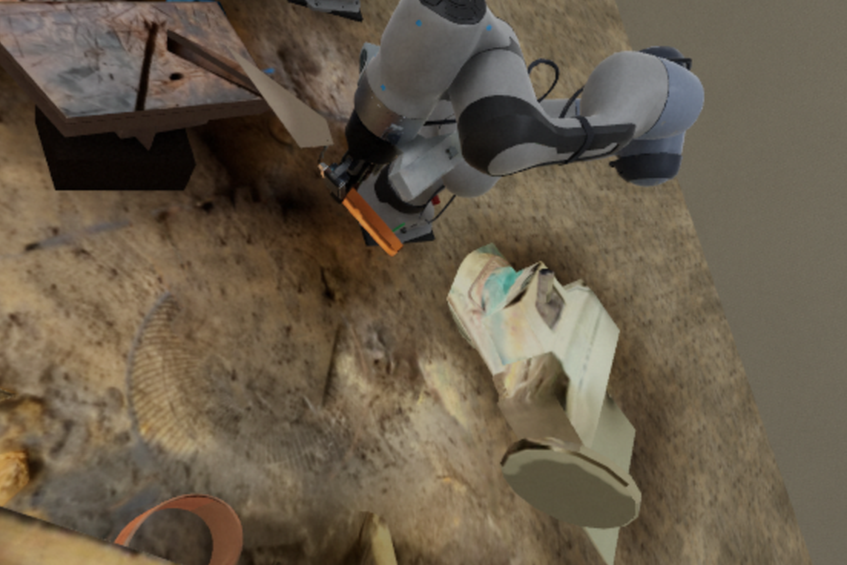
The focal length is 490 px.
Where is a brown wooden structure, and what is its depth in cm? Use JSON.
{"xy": [120, 128], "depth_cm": 68.3}
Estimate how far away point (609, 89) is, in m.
0.642
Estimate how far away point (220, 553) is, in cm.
77.1
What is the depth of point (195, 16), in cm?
76.2
